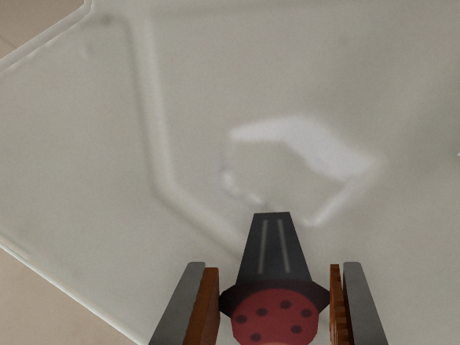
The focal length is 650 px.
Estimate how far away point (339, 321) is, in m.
0.125
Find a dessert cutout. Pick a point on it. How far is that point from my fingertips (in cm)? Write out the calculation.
Where the fingertips would meet: at (274, 293), depth: about 15.0 cm
Dessert cutout: at (275, 292), depth: about 14.7 cm
Forward = object depth - fingertip depth = 14.7 - 15.0 = -0.3 cm
Right of the fingertips: about 0.0 cm
Down from the fingertips: about -0.1 cm
Total distance = sqrt(forward^2 + right^2 + down^2) = sqrt((-0.3)^2 + 0.0^2 + (-0.1)^2) = 0.3 cm
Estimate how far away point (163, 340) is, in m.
0.119
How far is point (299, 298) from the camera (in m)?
0.148
